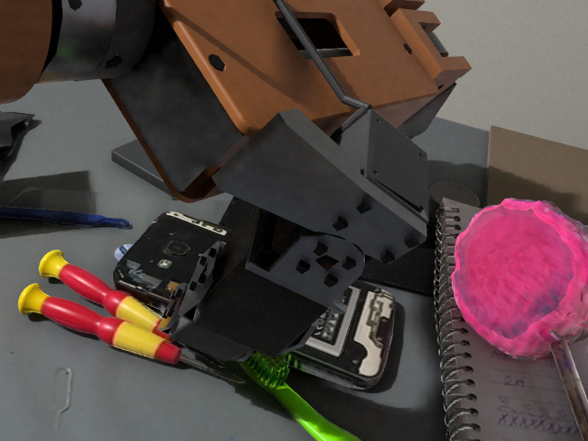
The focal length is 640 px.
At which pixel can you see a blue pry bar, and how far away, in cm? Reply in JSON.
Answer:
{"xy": [39, 214], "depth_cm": 37.7}

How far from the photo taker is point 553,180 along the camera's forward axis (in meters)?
0.503

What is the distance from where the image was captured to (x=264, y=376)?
30.4cm

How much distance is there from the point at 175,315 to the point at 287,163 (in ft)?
0.379

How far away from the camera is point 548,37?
1.021 m

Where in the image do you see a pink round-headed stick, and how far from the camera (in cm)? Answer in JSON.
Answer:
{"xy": [543, 274], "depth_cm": 29.9}

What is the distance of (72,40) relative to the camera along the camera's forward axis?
150mm

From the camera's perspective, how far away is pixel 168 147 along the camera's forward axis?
0.577 ft

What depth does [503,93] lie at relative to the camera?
3.579 ft

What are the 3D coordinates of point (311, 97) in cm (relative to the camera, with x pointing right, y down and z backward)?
(0.5, -3.6, -18.6)

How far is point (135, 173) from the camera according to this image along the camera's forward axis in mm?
429

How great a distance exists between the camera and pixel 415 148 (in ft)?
0.620

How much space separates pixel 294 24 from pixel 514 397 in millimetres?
210

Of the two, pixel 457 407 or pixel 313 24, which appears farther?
pixel 457 407

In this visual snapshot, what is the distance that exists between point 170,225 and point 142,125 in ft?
0.656

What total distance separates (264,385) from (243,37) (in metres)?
0.181

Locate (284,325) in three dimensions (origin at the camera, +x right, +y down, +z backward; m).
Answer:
(-0.003, 0.035, -0.216)

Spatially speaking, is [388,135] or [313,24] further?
[313,24]
